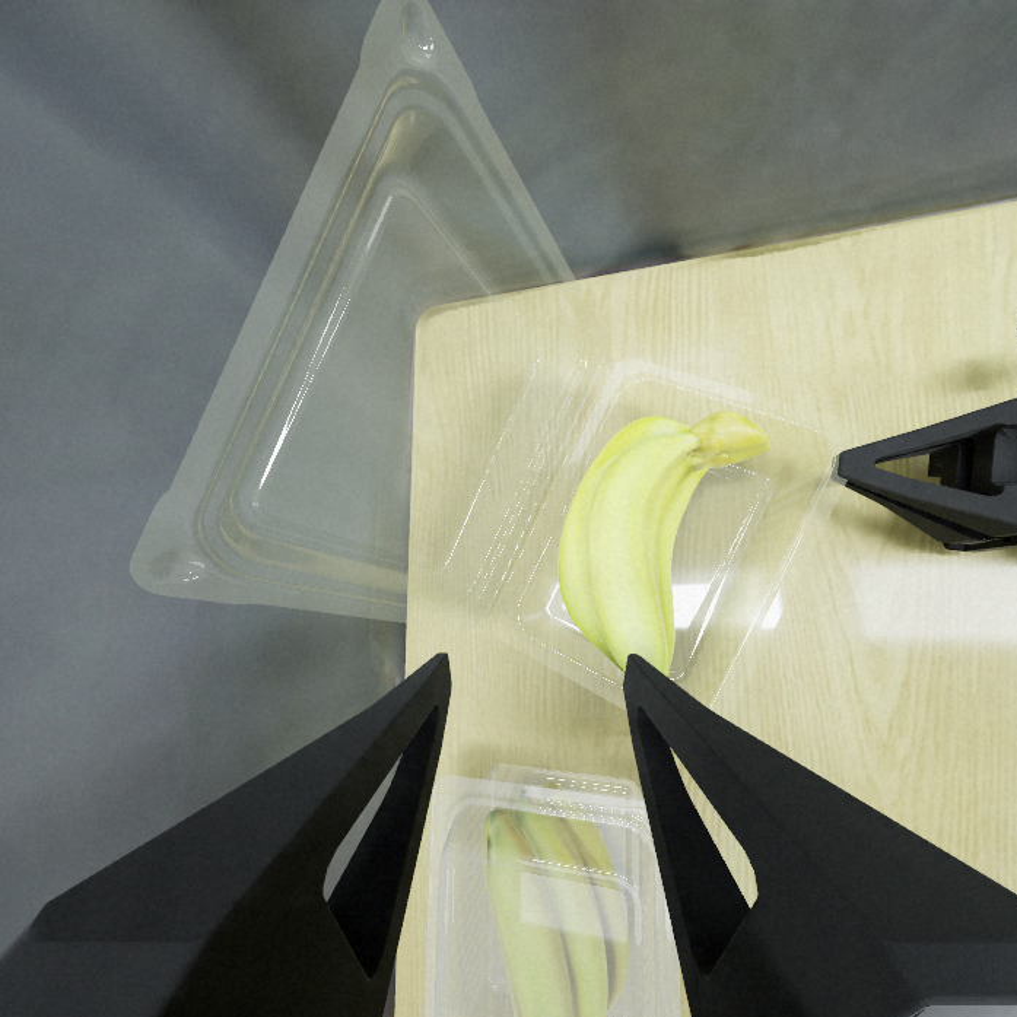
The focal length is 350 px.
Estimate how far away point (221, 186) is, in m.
0.19
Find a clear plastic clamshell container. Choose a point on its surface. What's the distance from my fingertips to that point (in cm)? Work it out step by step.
Where the fingertips would meet: at (537, 673), depth ≈ 10.8 cm
Clear plastic clamshell container: at (419, 495), depth ≈ 20.1 cm
Ahead = object depth − fingertip depth = 20.1 − 10.8 = 9.3 cm
Right of the fingertips ≈ -6.8 cm
Down from the fingertips ≈ -7.1 cm
Distance = √(ahead² + right² + down²) = √(9.3² + (-6.8)² + (-7.1)²) = 13.5 cm
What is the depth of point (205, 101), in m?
0.17
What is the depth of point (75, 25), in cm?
13.9
